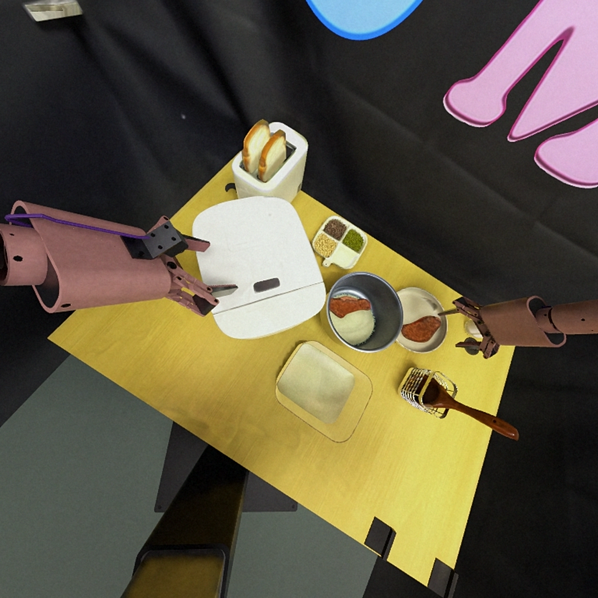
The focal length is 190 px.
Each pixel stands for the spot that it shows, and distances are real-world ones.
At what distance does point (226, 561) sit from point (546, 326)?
64.6 cm

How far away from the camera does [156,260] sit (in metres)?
0.202

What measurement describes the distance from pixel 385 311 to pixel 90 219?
1.963ft

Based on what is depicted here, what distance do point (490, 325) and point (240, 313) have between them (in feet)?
1.670

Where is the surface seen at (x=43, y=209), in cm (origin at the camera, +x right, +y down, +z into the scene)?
(-19.6, -6.9, 14.7)

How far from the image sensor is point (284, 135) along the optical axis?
473 mm

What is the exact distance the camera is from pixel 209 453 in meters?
0.555

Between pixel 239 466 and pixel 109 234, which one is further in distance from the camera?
pixel 239 466

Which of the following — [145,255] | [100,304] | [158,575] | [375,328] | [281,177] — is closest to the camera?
[100,304]

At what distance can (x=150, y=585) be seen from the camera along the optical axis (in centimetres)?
26.0

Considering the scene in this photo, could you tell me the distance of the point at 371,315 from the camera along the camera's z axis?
600 millimetres

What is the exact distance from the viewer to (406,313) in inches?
24.55

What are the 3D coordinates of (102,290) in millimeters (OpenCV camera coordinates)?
(-158, -7, 154)

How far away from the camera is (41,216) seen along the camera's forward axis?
0.140 meters

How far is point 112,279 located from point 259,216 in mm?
320

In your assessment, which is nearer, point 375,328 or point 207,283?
point 207,283

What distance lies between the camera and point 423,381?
0.554 m
